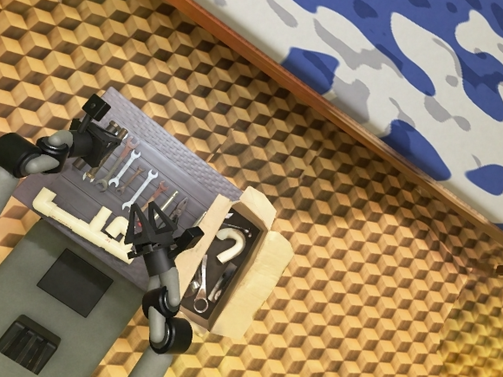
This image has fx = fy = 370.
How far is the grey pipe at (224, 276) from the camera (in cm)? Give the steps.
Actual size ≈ 11.9 cm
Edges: (210, 300), (233, 264)
Size in the image = √((233 - 210)² + (300 - 264)²) = 43 px
Distance = focal length · actual size / size in the image = 370 · 11.9 / 43 = 102.4 cm
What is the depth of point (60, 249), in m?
1.263
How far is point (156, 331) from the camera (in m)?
0.653
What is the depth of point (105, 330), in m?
1.273
